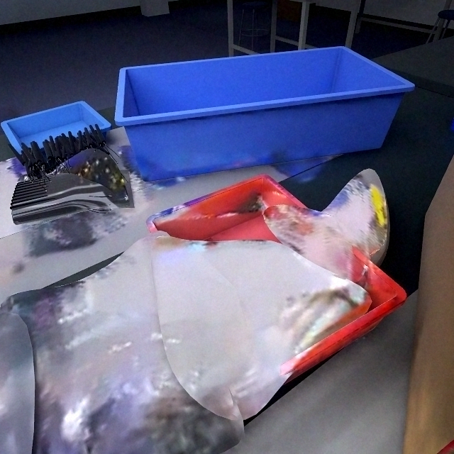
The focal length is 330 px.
Need the blue crate at pixel (225, 92)'s length. [inches]
22.6 inches.
Guess how far the blue crate at pixel (225, 92) is from the lens. [inches]
35.4 inches.
